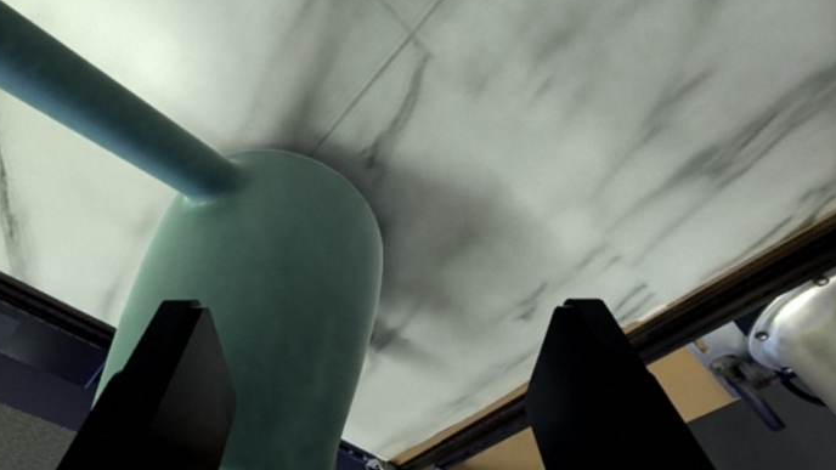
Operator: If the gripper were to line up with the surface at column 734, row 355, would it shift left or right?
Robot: right
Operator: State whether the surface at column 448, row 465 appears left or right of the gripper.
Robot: right
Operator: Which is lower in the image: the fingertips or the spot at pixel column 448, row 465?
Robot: the spot at pixel column 448, row 465
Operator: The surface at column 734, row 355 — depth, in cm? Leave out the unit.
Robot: 36.4
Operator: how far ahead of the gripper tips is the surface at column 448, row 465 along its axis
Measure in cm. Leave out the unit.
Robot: 16.9
